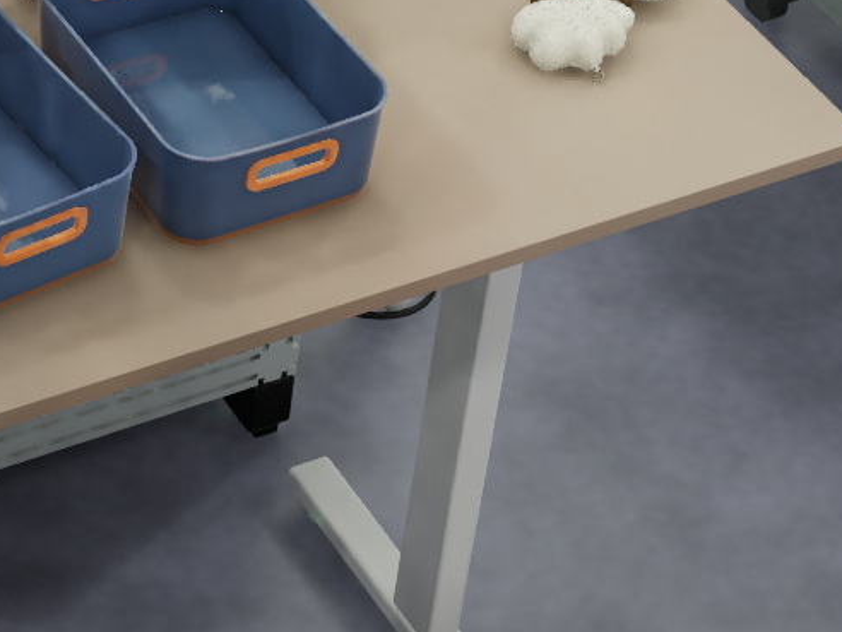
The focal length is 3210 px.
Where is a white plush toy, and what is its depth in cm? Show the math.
Location: (584, 17)
Edge pixels: (513, 17), (624, 46)
Span in pixels = sqrt((624 - 513)^2 + (46 - 17)^2) = 115 px
Physical span: about 9.7 cm
Distance = focal length * physical span / span in pixels = 3210 * 9.7 / 115 = 270.8 cm
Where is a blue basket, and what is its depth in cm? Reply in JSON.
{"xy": [279, 134], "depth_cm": 261.8}
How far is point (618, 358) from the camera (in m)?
3.770
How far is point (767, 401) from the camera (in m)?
3.734
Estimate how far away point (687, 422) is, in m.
3.695
